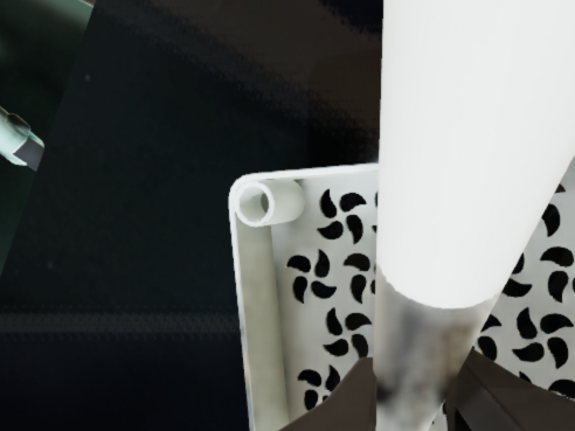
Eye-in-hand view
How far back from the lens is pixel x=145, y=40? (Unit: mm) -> 465 millimetres
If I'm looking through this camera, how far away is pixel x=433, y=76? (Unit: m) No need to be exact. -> 0.04 metres
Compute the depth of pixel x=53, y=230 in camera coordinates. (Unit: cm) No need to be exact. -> 48 centimetres
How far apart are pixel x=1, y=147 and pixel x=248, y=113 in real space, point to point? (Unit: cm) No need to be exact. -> 48 centimetres
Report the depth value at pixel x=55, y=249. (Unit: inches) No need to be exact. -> 19 inches
